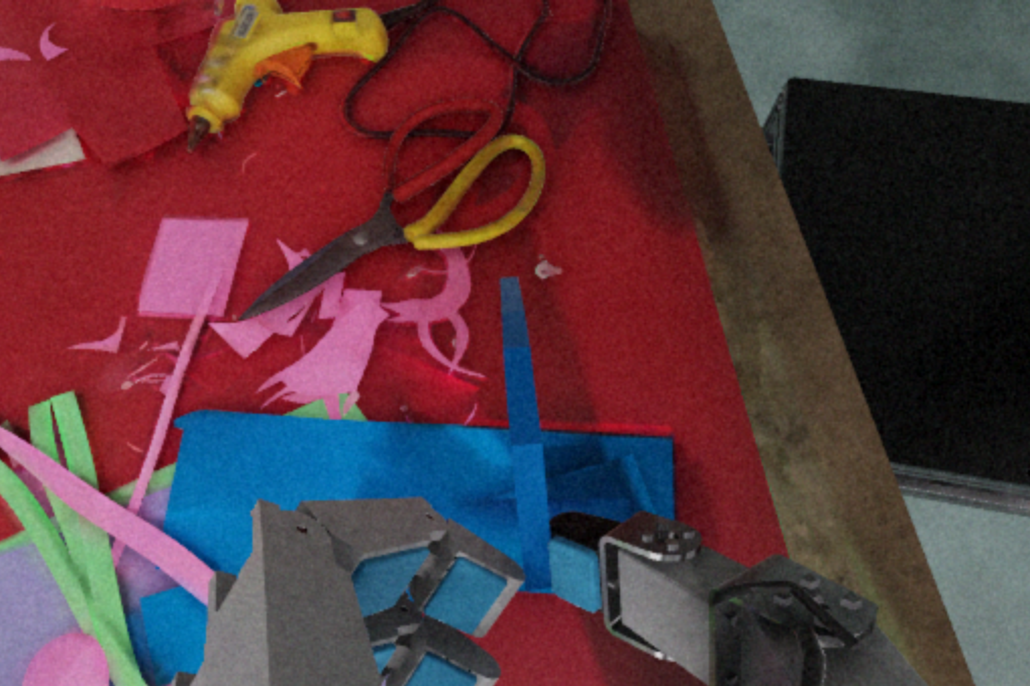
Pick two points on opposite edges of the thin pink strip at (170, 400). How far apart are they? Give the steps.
True size ≈ 14.5 cm
Edges: (131, 512), (217, 268)
Size in the image = √((217 − 131)² + (512 − 268)²) = 259 px
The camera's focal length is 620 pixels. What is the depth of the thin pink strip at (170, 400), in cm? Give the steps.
Depth = focal length × true size ÷ size in the image = 620 × 14.5 ÷ 259 = 34.7 cm
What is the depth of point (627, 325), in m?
0.351
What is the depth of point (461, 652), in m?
0.199
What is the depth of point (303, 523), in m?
0.151
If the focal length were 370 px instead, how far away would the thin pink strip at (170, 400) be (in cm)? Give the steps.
Depth = focal length × true size ÷ size in the image = 370 × 14.5 ÷ 259 = 20.7 cm
